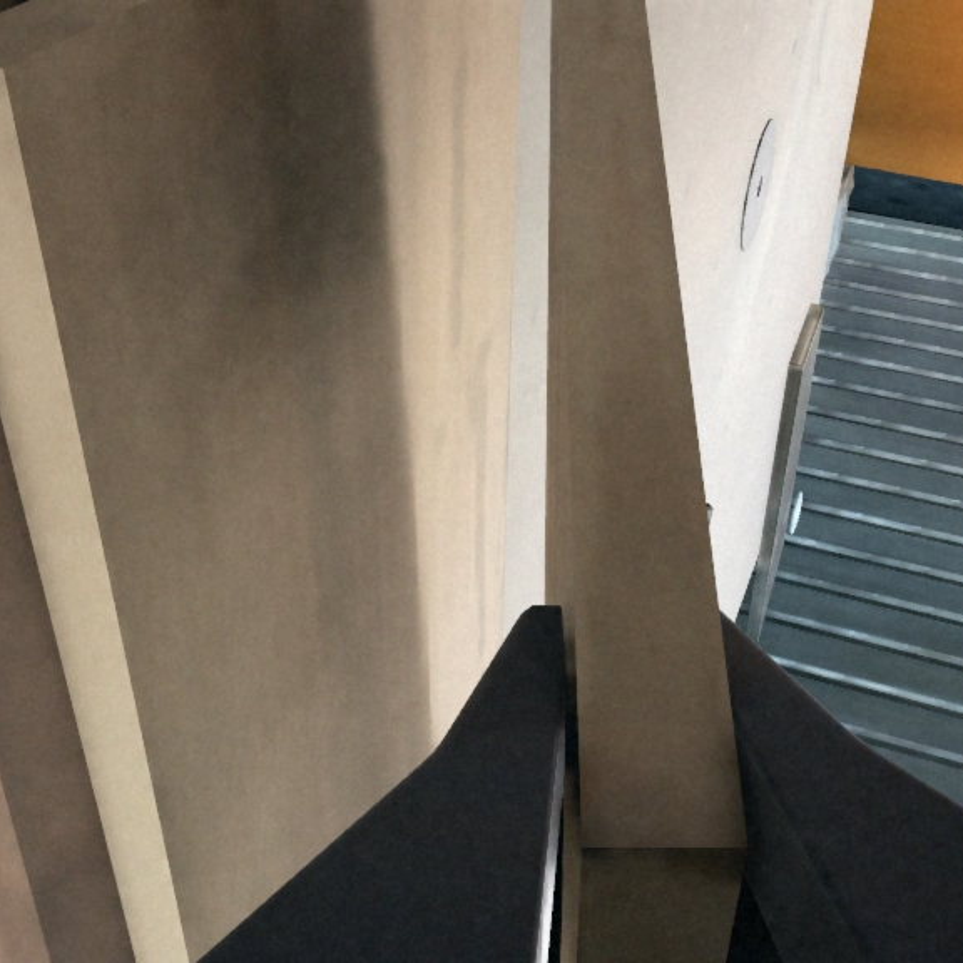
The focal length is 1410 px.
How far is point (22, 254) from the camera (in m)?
0.141
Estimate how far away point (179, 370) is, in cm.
17.1
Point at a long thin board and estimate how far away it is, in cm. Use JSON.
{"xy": [808, 360], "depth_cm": 158.4}
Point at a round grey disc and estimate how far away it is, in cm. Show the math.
Pixel: (749, 214)
Edges: (744, 252), (771, 118)
Apparent size = sqrt((771 - 744)^2 + (252 - 118)^2) = 137 px
Actual size ≈ 9.5 cm
Depth = focal length * actual size / apparent size = 1410 * 9.5 / 137 = 97.8 cm
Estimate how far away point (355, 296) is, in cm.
21.7
